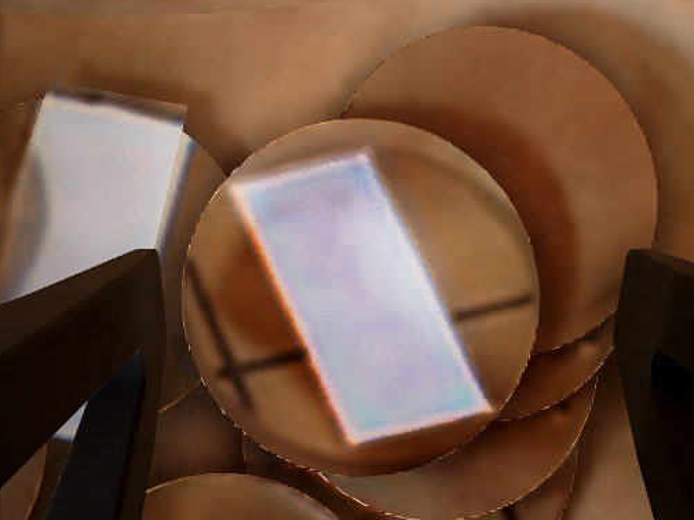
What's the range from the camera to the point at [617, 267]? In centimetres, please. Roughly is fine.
15
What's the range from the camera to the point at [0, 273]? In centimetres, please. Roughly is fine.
14
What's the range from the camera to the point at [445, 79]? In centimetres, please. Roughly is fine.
15
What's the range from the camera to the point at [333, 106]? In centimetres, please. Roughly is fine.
15
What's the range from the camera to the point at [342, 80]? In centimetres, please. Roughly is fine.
16
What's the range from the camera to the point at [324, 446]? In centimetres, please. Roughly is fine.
14
